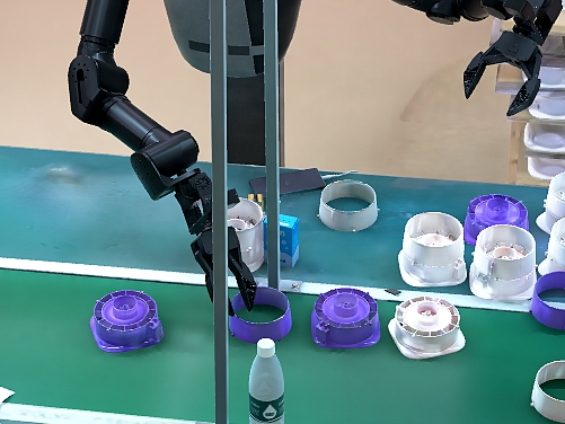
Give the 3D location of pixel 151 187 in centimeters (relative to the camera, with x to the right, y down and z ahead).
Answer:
(-25.9, -4.8, 364.4)

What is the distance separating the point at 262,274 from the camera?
381.7cm

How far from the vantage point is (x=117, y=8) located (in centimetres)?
381.5

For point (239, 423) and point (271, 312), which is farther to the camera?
point (271, 312)

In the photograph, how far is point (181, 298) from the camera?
3765 millimetres

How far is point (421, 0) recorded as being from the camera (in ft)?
12.913

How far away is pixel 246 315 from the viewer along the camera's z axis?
3.721 m

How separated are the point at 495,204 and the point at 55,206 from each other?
3.126ft

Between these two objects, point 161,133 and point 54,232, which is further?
point 54,232

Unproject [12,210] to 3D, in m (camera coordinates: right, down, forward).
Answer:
(-0.587, -0.004, 4.002)

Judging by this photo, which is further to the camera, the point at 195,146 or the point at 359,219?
the point at 359,219

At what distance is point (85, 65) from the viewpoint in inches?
147.87

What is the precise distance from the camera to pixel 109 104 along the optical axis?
3.752 meters

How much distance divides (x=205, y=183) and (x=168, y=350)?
13.32 inches

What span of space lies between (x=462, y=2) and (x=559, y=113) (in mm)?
845

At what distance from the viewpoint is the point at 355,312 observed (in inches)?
143.68

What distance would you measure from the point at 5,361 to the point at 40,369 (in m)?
0.075
